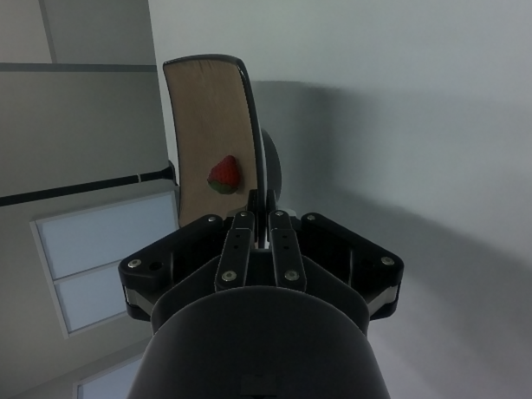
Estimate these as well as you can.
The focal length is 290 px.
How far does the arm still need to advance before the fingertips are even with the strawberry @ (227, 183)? About 5.4 cm along the axis.
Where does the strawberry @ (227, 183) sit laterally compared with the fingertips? Looks like 3.2 cm to the left.
